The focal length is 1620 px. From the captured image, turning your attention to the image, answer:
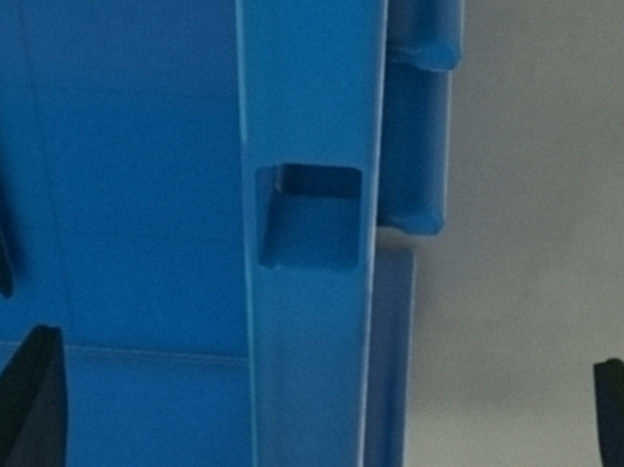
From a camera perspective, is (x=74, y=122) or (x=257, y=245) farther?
(x=74, y=122)

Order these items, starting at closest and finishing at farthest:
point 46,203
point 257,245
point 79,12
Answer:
point 257,245 < point 79,12 < point 46,203

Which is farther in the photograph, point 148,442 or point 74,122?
point 148,442

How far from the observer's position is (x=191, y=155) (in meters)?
0.270

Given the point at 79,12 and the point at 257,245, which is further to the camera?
the point at 79,12

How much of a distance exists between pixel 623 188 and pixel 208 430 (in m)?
0.088

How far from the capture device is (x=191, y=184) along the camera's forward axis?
0.275m

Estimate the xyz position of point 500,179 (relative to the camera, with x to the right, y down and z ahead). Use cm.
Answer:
(3.2, -0.9, 27.4)

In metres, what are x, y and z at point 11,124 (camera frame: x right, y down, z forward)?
(-0.049, -0.018, 0.268)

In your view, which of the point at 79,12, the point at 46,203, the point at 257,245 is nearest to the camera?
the point at 257,245

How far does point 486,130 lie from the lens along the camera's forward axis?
0.265 m

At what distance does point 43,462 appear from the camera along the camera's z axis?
16.6 centimetres

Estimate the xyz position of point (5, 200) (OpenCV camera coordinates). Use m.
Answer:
(-0.053, -0.006, 0.282)

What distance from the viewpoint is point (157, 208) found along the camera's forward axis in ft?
0.919

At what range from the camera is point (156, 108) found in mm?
263

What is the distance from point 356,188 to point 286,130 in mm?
22

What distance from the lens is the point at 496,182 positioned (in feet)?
0.899

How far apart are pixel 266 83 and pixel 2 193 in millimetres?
178

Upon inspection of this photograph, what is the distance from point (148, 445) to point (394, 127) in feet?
0.556

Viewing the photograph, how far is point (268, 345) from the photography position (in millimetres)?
131

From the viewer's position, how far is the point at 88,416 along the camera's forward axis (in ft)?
0.988

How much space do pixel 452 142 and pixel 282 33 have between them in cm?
16.3

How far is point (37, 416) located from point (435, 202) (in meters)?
0.053
